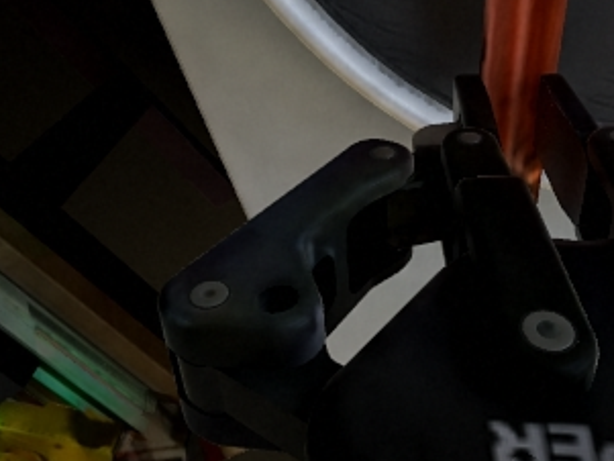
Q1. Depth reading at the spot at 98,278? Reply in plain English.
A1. 25.3in.

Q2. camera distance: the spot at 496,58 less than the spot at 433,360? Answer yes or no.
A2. No.

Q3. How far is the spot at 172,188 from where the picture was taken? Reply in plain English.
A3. About 56.1in.

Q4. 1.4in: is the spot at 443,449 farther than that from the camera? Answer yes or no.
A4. Yes.

